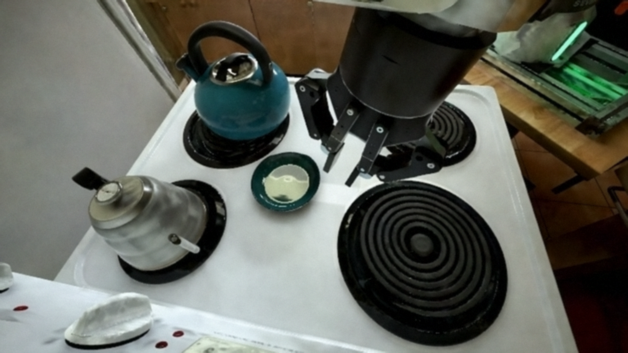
(1) Which is at a greater distance from the camera, the stove knob at (x=136, y=317) or the silver gooseneck kettle at (x=172, y=232)?
Solution: The silver gooseneck kettle, it's more distant.
(2) depth from camera for the blue kettle at (x=251, y=118)
Solution: The depth is 438 millimeters.
(3) Using depth, how far is the silver gooseneck kettle at (x=172, y=232) from the stove knob at (x=136, y=317)?
Solution: Straight line: 167 millimeters.
(4) which of point (x=372, y=125) and point (x=15, y=103) does the camera see from farther away
Solution: point (x=15, y=103)
(5) Give me the depth of the dark teal small dish at (x=293, y=170).
Solution: Its depth is about 454 millimeters.
(6) Give me the depth of point (x=130, y=19).
Solution: I'd estimate 699 millimeters.
(7) For this image, is the camera closer to point (x=284, y=164) or not, when compared with point (x=122, y=234)?
Solution: No
(8) From the camera, how far is point (x=2, y=185)?
Solution: 460 millimeters or so.
